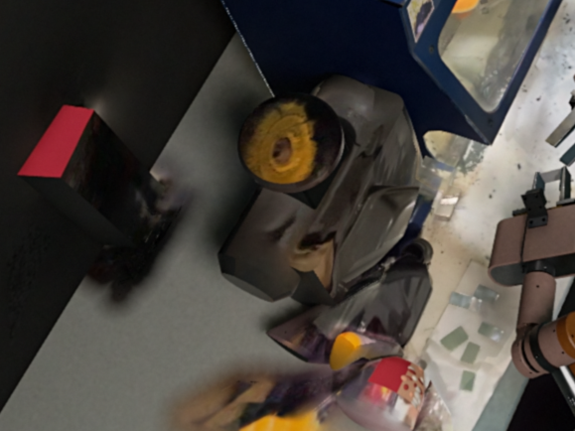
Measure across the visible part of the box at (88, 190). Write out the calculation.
Physical size ≈ 13.5 cm
Opposite edges: (67, 216), (126, 146)
Apparent size = √((126 - 67)² + (216 - 146)²) = 92 px
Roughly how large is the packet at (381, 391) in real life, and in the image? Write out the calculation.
Physical size ≈ 10.9 cm
Opposite edges: (367, 429), (396, 356)
Apparent size = √((396 - 367)² + (429 - 356)²) = 79 px
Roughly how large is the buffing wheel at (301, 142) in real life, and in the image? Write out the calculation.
Physical size ≈ 13.8 cm
Opposite edges: (237, 142), (343, 142)
Apparent size = 343 - 237 = 106 px
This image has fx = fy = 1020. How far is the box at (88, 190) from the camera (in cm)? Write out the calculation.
Depth = focal length · physical size / apparent size = 1020 · 13.5 / 92 = 149.7 cm
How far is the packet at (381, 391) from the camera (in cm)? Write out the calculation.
Depth = focal length · physical size / apparent size = 1020 · 10.9 / 79 = 140.7 cm
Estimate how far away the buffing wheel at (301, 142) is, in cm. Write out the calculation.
Depth = focal length · physical size / apparent size = 1020 · 13.8 / 106 = 132.8 cm
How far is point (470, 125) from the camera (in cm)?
140.9
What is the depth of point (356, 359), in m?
1.442
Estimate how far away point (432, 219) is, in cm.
157.4
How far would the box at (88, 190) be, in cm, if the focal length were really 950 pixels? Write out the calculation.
Depth = focal length · physical size / apparent size = 950 · 13.5 / 92 = 139.4 cm
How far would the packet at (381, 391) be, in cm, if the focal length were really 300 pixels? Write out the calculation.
Depth = focal length · physical size / apparent size = 300 · 10.9 / 79 = 41.4 cm
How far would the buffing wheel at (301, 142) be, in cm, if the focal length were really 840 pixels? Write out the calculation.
Depth = focal length · physical size / apparent size = 840 · 13.8 / 106 = 109.4 cm
